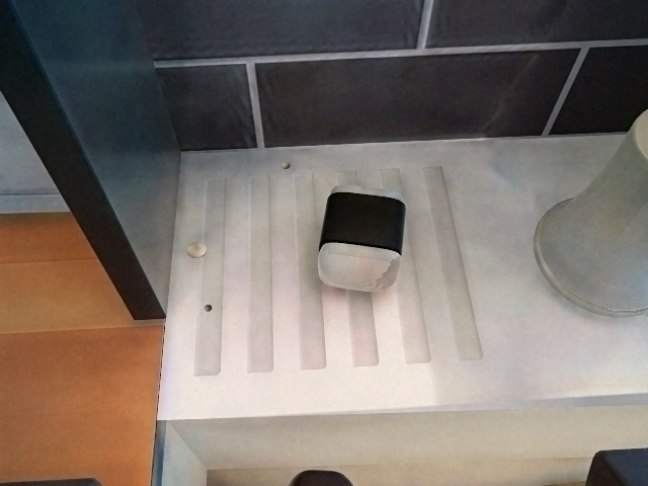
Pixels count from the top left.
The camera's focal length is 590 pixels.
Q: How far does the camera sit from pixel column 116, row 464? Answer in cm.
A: 19.4 cm.
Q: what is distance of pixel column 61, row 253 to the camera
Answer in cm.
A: 23.7 cm.
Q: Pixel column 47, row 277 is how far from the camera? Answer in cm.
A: 23.1 cm.
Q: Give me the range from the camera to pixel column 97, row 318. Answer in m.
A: 0.222 m.
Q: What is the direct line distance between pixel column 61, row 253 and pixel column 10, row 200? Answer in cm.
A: 3.1 cm.
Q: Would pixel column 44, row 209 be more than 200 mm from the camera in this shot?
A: Yes.
